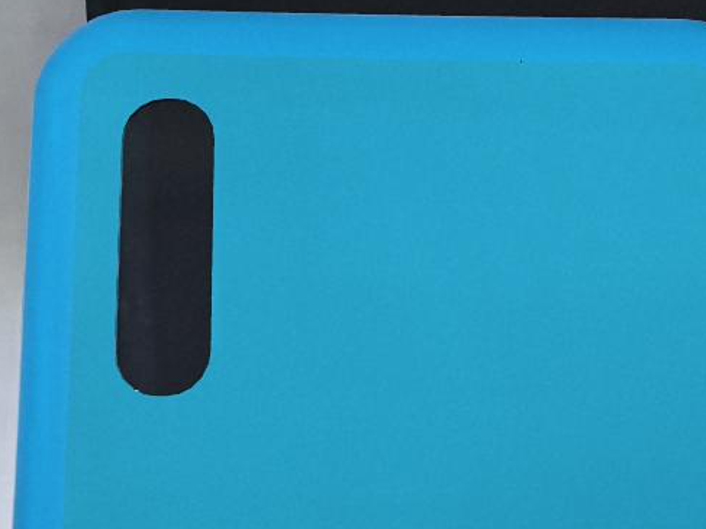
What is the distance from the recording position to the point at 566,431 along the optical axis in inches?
3.85

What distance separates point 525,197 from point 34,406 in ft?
0.16

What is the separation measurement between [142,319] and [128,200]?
1.8 centimetres

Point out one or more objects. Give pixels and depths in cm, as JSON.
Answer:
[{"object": "blue phone back cover", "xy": [437, 470], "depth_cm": 9.8}]

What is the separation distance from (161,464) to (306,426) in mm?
13

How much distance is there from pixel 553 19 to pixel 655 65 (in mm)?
11

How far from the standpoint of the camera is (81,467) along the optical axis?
0.324 ft

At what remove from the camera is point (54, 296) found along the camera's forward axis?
4.01 inches

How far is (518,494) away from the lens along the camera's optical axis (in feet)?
0.32

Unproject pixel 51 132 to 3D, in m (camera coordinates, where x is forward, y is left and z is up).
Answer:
(0.105, 0.029, 0.013)

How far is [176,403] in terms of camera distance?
100 mm

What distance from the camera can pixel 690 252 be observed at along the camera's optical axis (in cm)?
10.0

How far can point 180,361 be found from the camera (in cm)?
16.1

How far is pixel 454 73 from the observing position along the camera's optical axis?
0.10 metres

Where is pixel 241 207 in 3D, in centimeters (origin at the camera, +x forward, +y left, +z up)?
(10.2, 1.0, 0.5)
